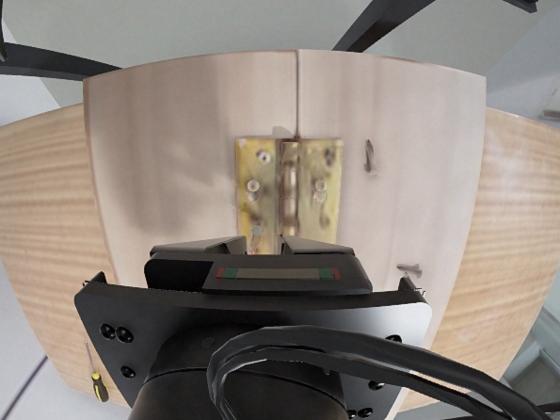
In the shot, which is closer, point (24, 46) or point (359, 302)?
point (359, 302)

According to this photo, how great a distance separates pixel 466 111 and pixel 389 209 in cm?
10.9

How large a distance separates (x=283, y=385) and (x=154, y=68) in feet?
0.69

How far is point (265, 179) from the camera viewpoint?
19.5 cm

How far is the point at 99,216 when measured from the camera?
207 millimetres

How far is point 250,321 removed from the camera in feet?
0.20

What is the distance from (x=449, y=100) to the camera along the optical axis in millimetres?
178

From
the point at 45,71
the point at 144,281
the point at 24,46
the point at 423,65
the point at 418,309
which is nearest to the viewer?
the point at 418,309

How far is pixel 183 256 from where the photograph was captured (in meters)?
0.08

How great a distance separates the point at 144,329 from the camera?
0.209 ft

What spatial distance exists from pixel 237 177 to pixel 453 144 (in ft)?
0.57

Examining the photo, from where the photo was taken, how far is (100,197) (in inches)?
7.92

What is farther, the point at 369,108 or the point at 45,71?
the point at 45,71

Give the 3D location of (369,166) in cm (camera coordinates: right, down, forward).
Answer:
(6.7, -3.3, 19.6)

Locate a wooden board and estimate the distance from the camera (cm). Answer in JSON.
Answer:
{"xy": [162, 155], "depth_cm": 19.2}

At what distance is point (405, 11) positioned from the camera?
0.28 m

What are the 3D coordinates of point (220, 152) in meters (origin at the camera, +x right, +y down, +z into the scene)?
(-0.043, -0.042, 0.192)

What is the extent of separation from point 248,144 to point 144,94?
3.55 inches
